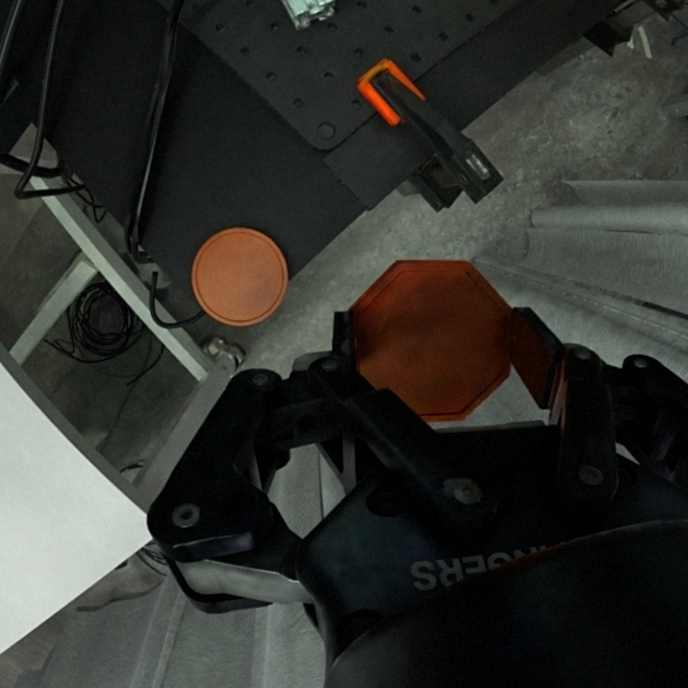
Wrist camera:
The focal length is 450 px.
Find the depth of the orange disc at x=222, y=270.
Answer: 29.2 cm.
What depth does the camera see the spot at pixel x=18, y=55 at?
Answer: 23.6 cm.
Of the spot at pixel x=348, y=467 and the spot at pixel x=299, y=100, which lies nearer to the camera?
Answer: The spot at pixel x=348, y=467.
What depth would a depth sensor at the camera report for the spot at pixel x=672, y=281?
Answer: 58.3 cm.
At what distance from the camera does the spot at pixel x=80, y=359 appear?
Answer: 117.2 cm.
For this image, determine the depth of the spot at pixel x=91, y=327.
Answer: 112.9 cm.
